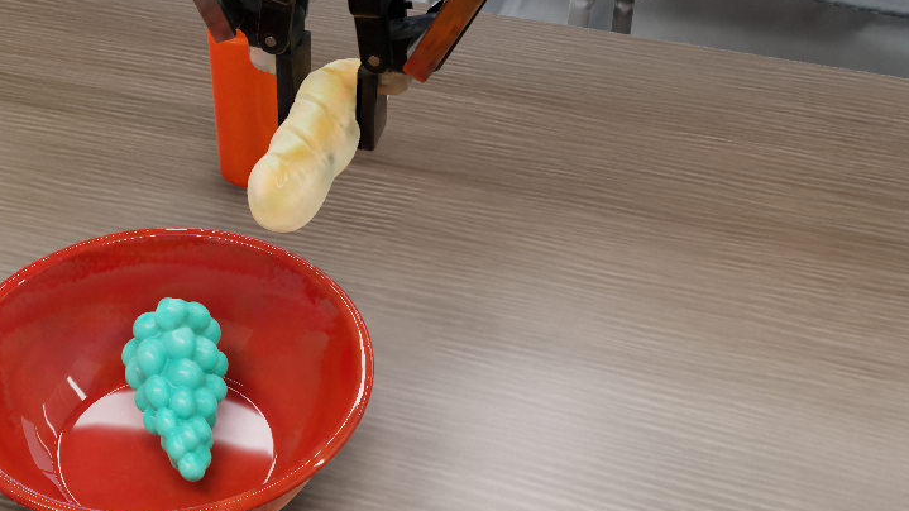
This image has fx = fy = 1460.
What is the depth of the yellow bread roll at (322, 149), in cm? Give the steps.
True size: about 2.9 cm
Opposite edges: (280, 125), (347, 164)
Size in pixels = sqrt((347 - 280)^2 + (164 - 125)^2) = 78 px
Depth = focal length * true size / size in pixels = 1460 * 2.9 / 78 = 54.3 cm
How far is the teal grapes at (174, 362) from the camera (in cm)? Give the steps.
True size: about 7.1 cm
Opposite edges: (160, 300), (201, 477)
Size in pixels = sqrt((201 - 160)^2 + (477 - 300)^2) = 182 px
Depth = focal length * true size / size in pixels = 1460 * 7.1 / 182 = 57.0 cm
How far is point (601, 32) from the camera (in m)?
0.819
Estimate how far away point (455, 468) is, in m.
0.573
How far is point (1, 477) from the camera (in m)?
0.500
